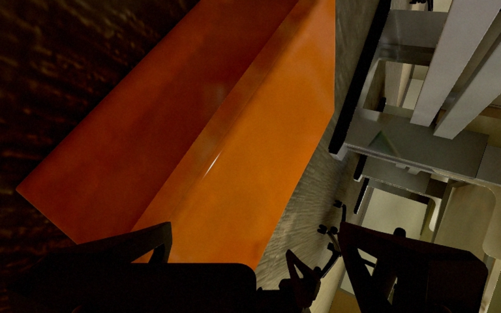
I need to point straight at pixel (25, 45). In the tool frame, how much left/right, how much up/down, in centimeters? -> left by 19.8 centimeters, up by 11.3 centimeters
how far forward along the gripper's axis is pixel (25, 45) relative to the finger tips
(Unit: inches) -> 4.5 inches
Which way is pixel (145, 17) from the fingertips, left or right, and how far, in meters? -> left by 0.127 meters
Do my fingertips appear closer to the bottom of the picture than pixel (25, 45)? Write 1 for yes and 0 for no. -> 1
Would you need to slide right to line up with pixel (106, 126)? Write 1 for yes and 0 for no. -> 0
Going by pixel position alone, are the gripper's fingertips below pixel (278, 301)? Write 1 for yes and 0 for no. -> 0
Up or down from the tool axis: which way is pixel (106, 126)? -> up
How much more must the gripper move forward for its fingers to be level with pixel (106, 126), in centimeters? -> 13.8 centimeters
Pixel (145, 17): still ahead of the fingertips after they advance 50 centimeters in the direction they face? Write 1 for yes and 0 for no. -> 0
